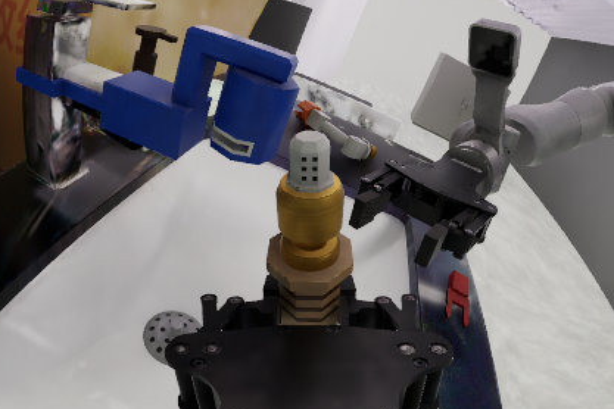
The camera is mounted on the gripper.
Operator: is the grey perforated cylinder @ (309, 155) thinner than 30 millimetres across
Answer yes or no.
Robot: yes
Operator: Give the depth of the pump bottle @ (147, 56) relative to the camera. Give it in mm. Leave out the unit.
Robot: 302
Operator: Work out how long the grey perforated cylinder @ (309, 155) is. Give it in mm. Leave out the unit.
Robot: 20
